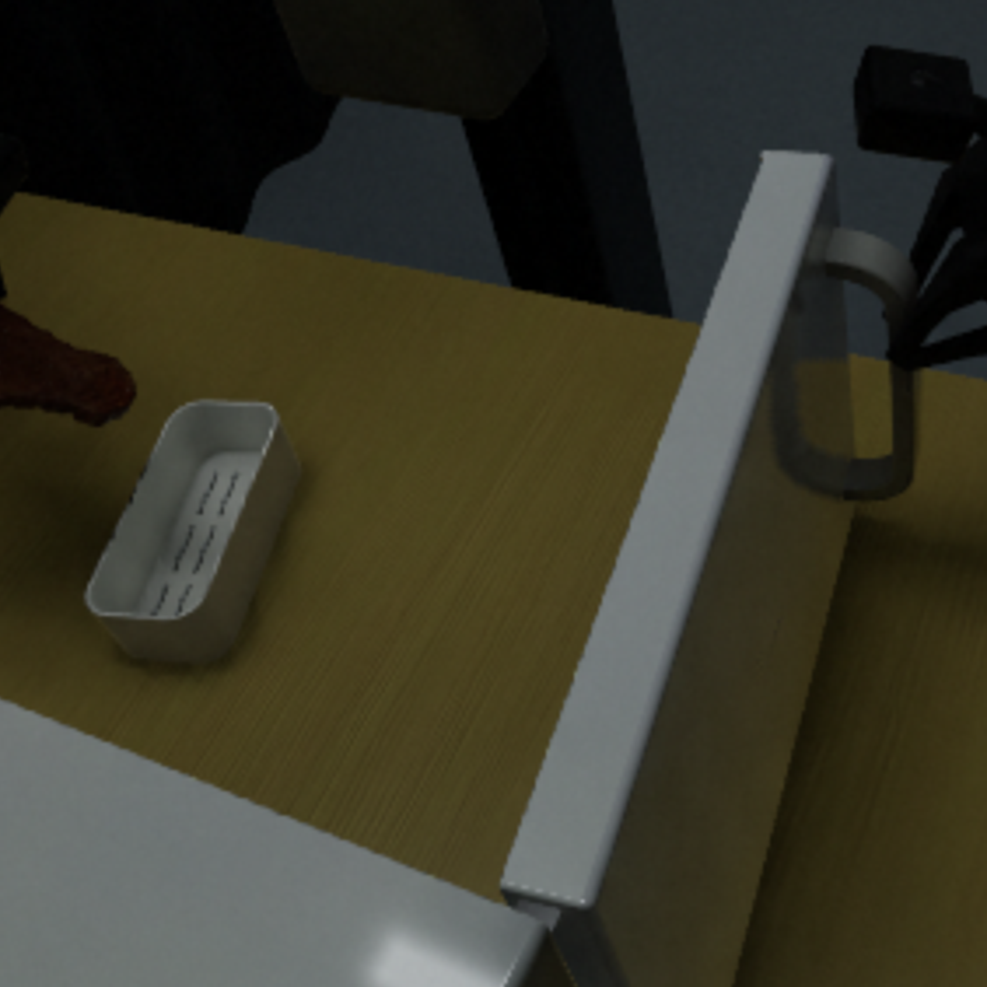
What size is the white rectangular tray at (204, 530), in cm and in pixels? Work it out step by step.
Physical size ≈ 16.8 cm
Edges: (139, 657), (262, 402)
Apparent size = √((262 − 139)² + (657 − 402)²) = 283 px
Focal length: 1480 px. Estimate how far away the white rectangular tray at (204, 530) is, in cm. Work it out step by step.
Distance = focal length × physical size ÷ apparent size = 1480 × 16.8 ÷ 283 = 87.9 cm
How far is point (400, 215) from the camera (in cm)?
217.9
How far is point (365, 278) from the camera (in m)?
1.023
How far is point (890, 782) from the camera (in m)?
0.709
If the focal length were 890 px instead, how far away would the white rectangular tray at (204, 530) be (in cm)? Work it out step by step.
Distance = focal length × physical size ÷ apparent size = 890 × 16.8 ÷ 283 = 52.8 cm
